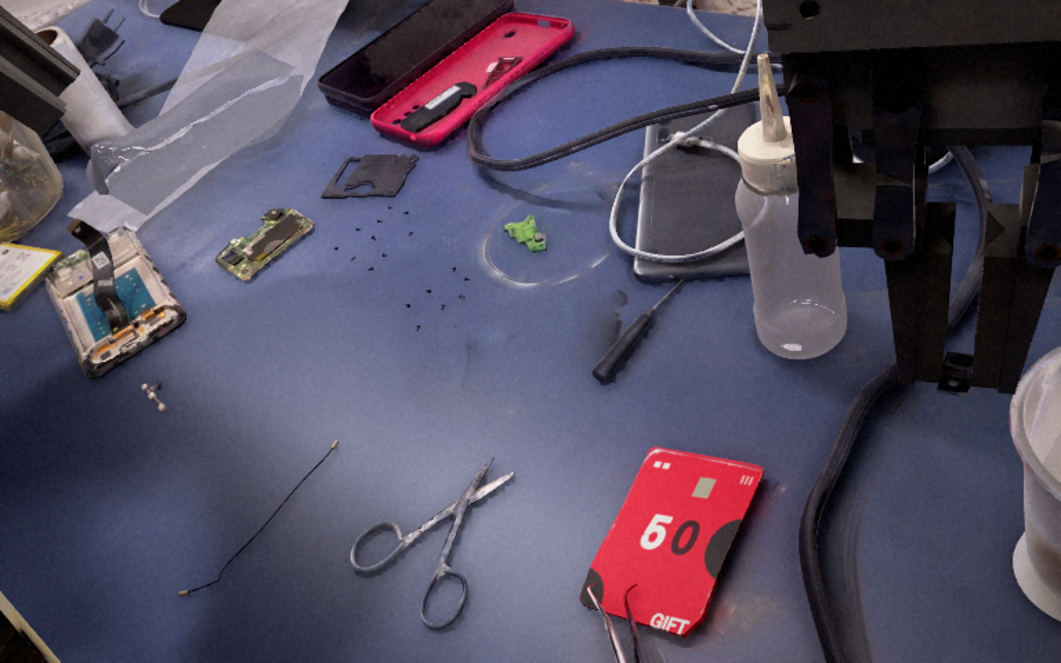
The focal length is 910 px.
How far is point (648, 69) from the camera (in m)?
0.66
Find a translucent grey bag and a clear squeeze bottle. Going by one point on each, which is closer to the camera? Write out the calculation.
Translucent grey bag: pixel (227, 90), depth ≈ 72.0 cm
Clear squeeze bottle: pixel (810, 285), depth ≈ 40.6 cm
Depths: 40.6 < 72.0
Closer: clear squeeze bottle
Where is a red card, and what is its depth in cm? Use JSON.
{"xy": [674, 539], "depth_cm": 39.0}
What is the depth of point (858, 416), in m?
0.40
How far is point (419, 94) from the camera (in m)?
0.72
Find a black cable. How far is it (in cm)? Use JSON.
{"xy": [696, 55], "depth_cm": 63.6}
